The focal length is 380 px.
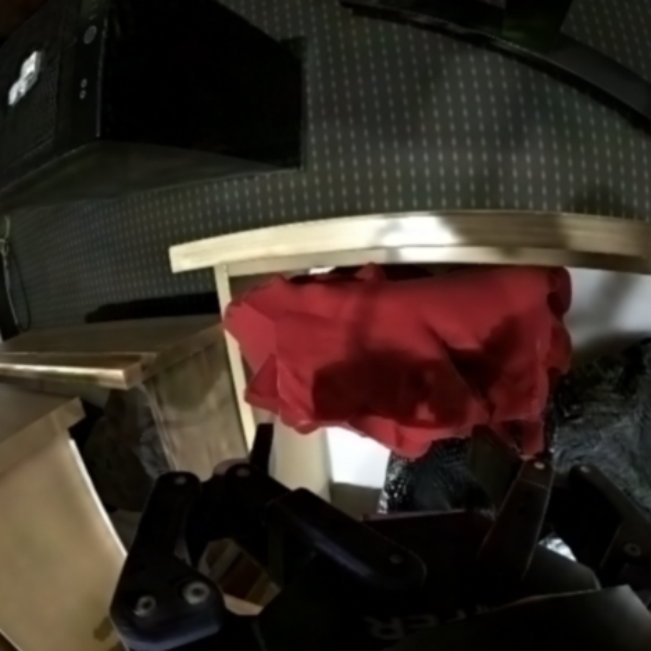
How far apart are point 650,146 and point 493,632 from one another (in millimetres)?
784

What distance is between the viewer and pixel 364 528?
74 mm

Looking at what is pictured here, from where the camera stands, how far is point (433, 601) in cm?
5.9

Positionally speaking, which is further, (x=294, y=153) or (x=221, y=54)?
(x=294, y=153)

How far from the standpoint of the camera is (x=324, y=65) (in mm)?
616

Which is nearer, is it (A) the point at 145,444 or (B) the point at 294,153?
(A) the point at 145,444

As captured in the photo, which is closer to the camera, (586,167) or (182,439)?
(182,439)

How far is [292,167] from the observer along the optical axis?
634mm

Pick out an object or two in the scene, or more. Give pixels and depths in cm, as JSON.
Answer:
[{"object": "black box", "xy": [139, 97], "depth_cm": 30.2}, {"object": "drawer", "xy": [54, 530], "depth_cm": 21.3}]

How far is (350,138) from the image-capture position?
0.644 metres

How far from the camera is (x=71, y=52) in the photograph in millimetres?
256

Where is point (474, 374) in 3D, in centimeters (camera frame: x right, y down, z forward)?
(8.6, 2.6, 20.5)

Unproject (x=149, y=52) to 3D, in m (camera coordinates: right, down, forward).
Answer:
(-0.175, -0.294, 0.296)

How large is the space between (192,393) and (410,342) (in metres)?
0.283

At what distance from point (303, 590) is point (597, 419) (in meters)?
0.284

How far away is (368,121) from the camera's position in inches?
24.56

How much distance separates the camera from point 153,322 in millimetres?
492

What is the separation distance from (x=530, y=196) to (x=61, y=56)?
686 mm
